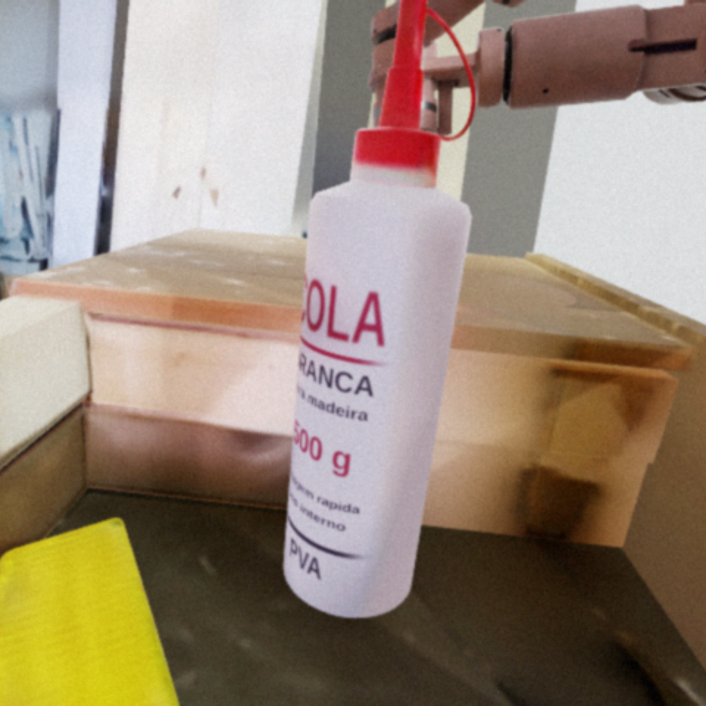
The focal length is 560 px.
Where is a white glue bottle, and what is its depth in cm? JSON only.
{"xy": [387, 327], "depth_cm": 19.4}
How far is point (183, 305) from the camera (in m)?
0.262
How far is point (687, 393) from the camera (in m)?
0.254
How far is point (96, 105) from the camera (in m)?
1.190
